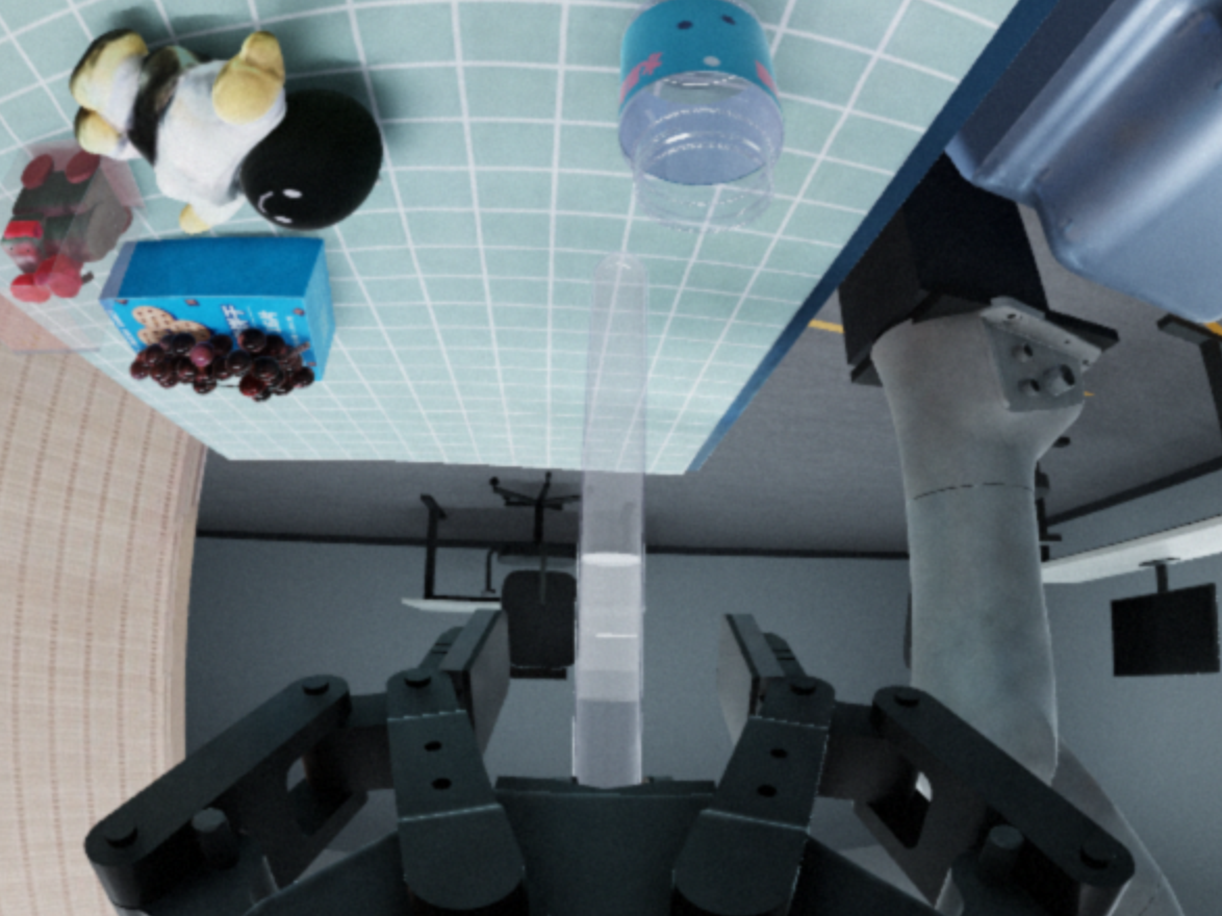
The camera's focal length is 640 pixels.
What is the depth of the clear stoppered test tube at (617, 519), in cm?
17.5
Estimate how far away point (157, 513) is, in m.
0.889
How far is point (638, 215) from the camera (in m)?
0.363
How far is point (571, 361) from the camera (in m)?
0.569
